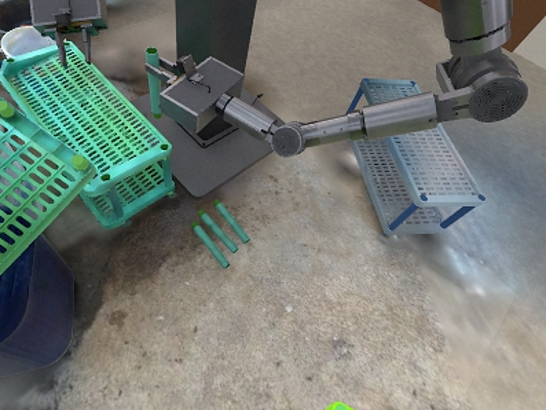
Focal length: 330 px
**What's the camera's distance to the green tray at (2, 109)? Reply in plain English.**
498 millimeters or so.

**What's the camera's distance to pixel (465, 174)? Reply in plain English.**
1034 millimeters or so.

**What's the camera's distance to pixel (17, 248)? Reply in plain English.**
465 millimeters or so.

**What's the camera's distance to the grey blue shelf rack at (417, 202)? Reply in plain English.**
938 millimeters or so.

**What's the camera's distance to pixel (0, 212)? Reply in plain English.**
479 millimeters or so.

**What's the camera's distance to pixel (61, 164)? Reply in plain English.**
523 millimeters or so.

